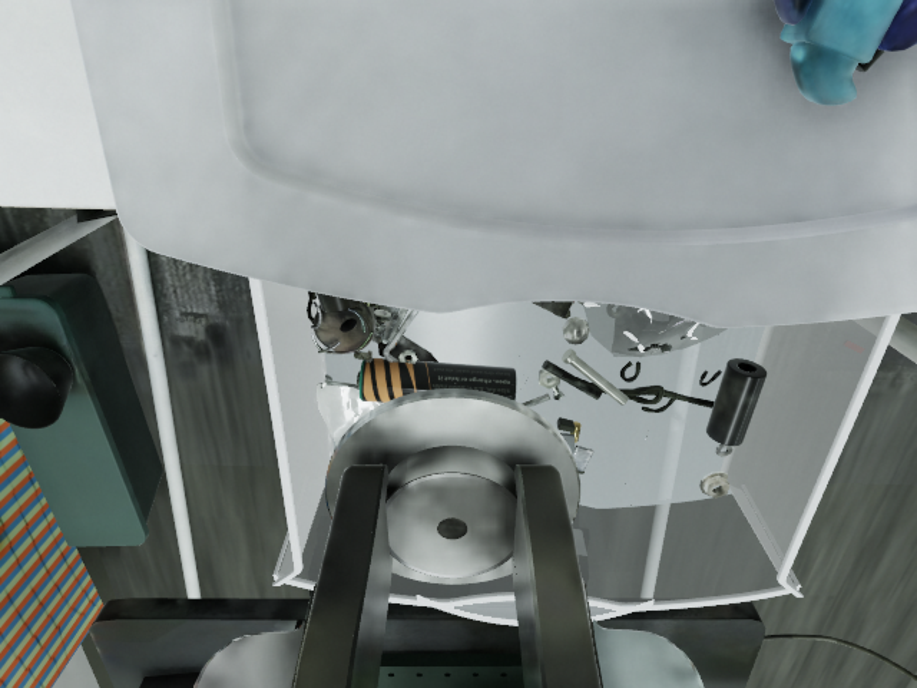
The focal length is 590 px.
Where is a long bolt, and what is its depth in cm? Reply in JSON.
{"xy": [585, 370], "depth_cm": 18.3}
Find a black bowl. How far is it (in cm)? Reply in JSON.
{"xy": [36, 383], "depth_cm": 109.2}
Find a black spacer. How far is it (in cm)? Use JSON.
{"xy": [732, 400], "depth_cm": 18.7}
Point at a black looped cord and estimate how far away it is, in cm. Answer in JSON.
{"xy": [661, 390], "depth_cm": 19.3}
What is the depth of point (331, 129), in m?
0.103
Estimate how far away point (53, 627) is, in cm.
126.7
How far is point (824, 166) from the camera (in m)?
0.106
